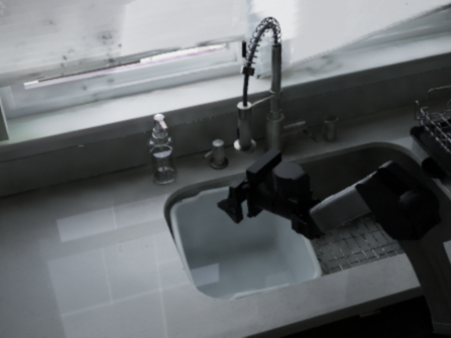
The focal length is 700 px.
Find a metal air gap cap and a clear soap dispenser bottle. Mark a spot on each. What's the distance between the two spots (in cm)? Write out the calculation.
Metal air gap cap: pixel (332, 136), depth ≈ 193.3 cm
Clear soap dispenser bottle: pixel (164, 158), depth ≈ 177.1 cm
Difference across the image ≈ 45.4 cm
Depth difference = 193.3 - 177.1 = 16.2 cm
Total distance = √(difference across the image² + depth difference²) = √(45.4² + 16.2²) = 48.2 cm
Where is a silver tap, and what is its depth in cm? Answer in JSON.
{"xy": [272, 123], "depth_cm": 183.7}
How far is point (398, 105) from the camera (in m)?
2.065
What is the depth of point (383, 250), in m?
1.911
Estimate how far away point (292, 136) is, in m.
1.885
